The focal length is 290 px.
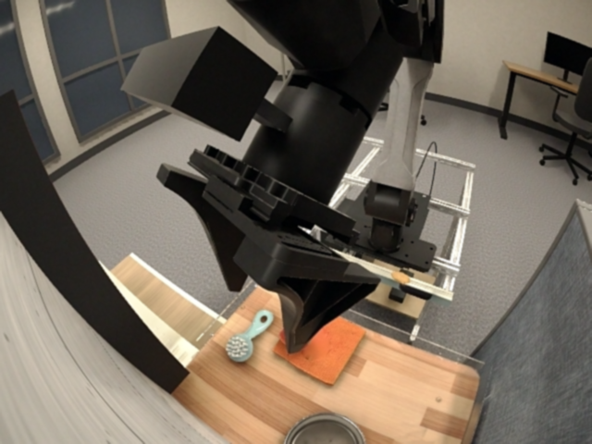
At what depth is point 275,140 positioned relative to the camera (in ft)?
0.466

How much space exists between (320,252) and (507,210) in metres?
1.914

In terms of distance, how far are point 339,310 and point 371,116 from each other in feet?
0.397

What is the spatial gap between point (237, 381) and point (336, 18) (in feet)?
1.383

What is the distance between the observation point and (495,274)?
115.9 cm

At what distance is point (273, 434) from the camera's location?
12.02 inches

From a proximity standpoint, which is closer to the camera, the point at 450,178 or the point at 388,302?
the point at 388,302

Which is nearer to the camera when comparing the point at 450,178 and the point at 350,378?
the point at 350,378

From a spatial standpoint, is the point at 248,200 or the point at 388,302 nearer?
the point at 248,200

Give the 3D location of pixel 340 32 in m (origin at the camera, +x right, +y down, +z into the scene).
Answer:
(0.018, -0.074, 0.097)

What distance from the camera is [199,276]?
1.309m

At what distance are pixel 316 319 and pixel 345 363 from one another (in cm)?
24.0

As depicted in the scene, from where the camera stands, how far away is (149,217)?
1697 millimetres

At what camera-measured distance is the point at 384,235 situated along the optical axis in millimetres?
498

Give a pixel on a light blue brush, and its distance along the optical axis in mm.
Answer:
(243,345), 394 mm

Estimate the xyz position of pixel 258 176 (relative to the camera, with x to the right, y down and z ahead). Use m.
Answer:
(-0.017, -0.021, 0.132)

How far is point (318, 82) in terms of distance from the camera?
0.141 metres

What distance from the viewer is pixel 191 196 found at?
178mm
